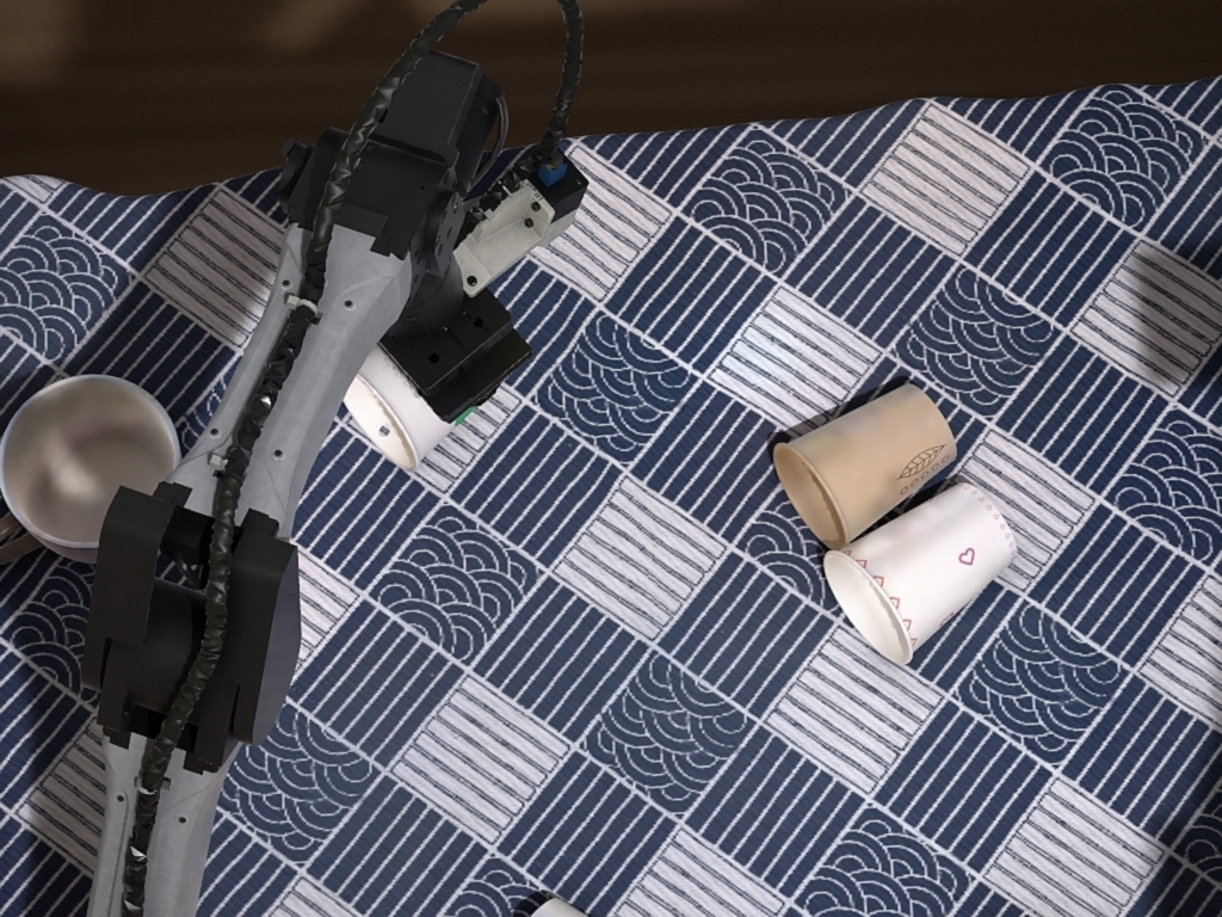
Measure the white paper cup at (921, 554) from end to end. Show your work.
Physical size ~ 11.0 cm
Edge pixels: (852, 622), (984, 494)
Size in pixels = sqrt((984 - 852)**2 + (622 - 494)**2) = 184 px
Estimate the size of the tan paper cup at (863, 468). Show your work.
Physical size ~ 10.5 cm
Edge pixels: (792, 505), (948, 426)
Size in pixels = sqrt((948 - 792)**2 + (505 - 426)**2) = 175 px
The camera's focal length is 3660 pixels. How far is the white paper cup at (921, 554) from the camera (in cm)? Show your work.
Distance from the camera = focal length * physical size / size in pixels = 3660 * 11.0 / 184 = 218.8 cm
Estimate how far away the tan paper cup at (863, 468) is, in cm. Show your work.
Distance from the camera = focal length * physical size / size in pixels = 3660 * 10.5 / 175 = 219.6 cm
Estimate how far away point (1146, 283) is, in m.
2.187
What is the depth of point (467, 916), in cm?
208.0
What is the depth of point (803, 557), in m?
2.140
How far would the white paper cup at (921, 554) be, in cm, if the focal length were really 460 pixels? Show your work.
Distance from the camera = focal length * physical size / size in pixels = 460 * 11.0 / 184 = 27.5 cm
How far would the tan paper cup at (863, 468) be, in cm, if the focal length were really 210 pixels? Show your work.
Distance from the camera = focal length * physical size / size in pixels = 210 * 10.5 / 175 = 12.6 cm
